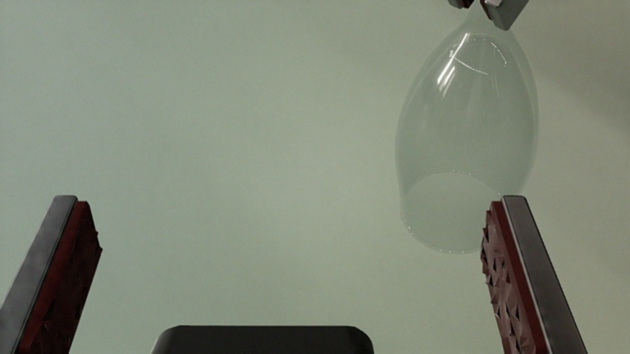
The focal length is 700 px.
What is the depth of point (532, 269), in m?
0.135
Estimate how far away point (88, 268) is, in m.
0.151
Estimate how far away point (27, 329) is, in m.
0.124
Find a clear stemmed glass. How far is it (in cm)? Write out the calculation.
Position in the image: (458, 161)
Edge pixels: (404, 99), (534, 164)
Apparent size = √((534 − 404)² + (164 − 99)²) = 145 px
Real size ≈ 5.7 cm
Distance from the camera = focal length × real size ÷ apparent size = 700 × 5.7 ÷ 145 = 27.5 cm
